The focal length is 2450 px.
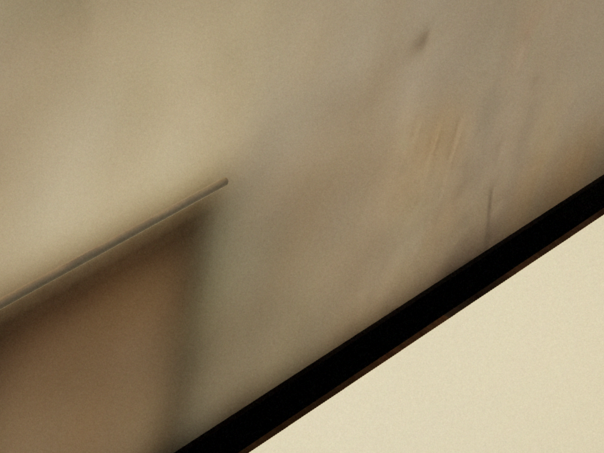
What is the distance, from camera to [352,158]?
5.073 meters

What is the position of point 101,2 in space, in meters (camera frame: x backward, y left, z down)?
(-4.109, 0.337, -0.376)

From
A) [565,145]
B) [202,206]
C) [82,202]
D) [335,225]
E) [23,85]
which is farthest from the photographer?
[565,145]

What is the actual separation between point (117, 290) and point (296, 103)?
540mm

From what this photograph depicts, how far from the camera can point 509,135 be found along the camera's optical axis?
5638mm

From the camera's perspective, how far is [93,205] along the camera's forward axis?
4.367 meters

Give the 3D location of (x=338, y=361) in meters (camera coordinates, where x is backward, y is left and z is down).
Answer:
(-5.419, -0.081, 0.300)

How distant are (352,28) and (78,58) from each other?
85.3cm

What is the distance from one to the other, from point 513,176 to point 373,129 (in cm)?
75.6

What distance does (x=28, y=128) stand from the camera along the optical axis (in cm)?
410.1

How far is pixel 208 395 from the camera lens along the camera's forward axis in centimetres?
503.3

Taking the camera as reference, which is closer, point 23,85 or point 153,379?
point 23,85

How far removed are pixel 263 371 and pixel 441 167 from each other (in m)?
0.636

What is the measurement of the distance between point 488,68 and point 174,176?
110.1cm

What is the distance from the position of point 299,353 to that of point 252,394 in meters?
0.156

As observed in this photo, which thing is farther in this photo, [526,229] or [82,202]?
[526,229]

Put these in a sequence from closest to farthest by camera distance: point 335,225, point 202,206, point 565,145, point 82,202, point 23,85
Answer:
point 23,85 → point 82,202 → point 202,206 → point 335,225 → point 565,145

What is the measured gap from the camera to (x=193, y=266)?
4748 millimetres

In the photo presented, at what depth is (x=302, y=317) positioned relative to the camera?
5.213 m

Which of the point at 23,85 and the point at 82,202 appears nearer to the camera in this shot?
the point at 23,85

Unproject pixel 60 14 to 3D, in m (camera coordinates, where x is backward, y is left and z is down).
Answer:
(-4.031, 0.398, -0.349)

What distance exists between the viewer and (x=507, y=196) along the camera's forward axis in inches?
227.71

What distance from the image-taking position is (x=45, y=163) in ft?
13.739
